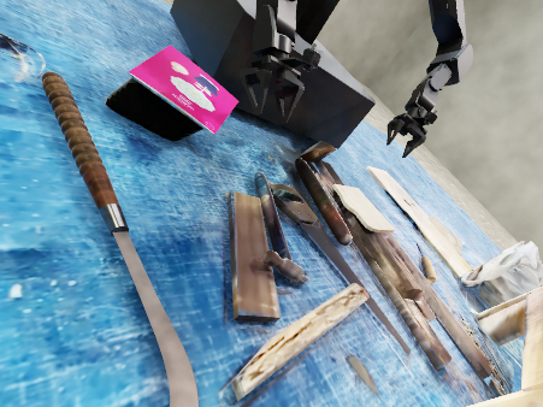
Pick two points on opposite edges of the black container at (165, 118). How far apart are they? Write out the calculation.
Physical span ≈ 6.8 cm
Opposite edges: (144, 127), (164, 100)
Apparent span = √((164 - 144)² + (127 - 100)²) = 34 px
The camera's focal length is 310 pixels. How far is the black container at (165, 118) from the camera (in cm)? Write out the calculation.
Depth = focal length × physical span / apparent span = 310 × 6.8 / 34 = 62.0 cm
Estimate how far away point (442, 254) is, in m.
1.189
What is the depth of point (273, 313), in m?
0.477
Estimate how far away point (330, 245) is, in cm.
73.5
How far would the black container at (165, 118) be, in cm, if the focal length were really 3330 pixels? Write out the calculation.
Depth = focal length × physical span / apparent span = 3330 × 6.8 / 34 = 666.0 cm
